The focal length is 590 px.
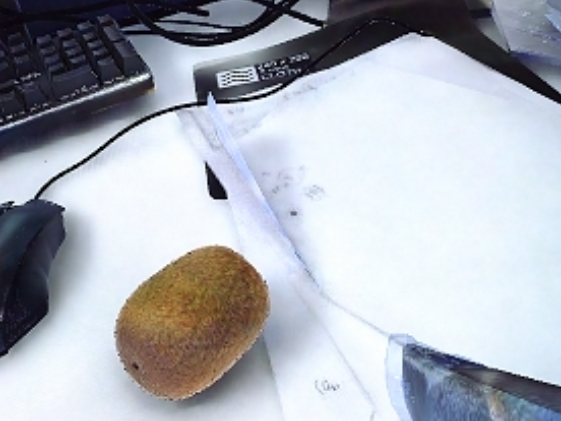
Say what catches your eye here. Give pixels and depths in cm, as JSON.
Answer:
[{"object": "black keyboard", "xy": [86, 70], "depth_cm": 44.0}, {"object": "black mouse", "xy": [13, 259], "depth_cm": 29.2}, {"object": "brown kiwi", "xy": [153, 340], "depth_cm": 22.4}]

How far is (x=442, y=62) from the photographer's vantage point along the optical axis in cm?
47.3

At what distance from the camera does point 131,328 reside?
0.230 m

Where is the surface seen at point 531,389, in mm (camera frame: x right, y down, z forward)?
(34, 24, 89)

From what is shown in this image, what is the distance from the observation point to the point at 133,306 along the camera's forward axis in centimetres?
23.4

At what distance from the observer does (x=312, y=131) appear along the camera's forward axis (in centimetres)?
40.8

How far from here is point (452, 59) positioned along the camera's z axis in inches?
18.67

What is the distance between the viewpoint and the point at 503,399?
0.287 feet

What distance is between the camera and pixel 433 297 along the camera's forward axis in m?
0.289

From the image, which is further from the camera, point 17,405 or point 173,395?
point 17,405

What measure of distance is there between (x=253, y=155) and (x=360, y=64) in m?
0.144

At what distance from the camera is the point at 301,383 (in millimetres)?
258

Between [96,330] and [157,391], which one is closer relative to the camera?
[157,391]

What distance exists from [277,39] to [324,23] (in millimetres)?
45

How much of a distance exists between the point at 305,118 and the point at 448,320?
0.621 feet

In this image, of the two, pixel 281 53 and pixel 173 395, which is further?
pixel 281 53

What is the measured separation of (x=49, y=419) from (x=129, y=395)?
36 mm

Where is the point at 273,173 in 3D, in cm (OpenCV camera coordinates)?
(-0.6, -2.3, 37.4)
